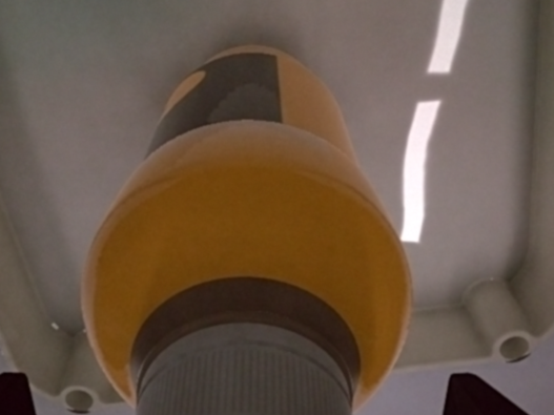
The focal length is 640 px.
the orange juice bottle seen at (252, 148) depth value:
10.6 centimeters.
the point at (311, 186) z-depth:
10.1 centimeters.
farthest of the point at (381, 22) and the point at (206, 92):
The point at (381, 22).
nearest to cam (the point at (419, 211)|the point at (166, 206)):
The point at (166, 206).
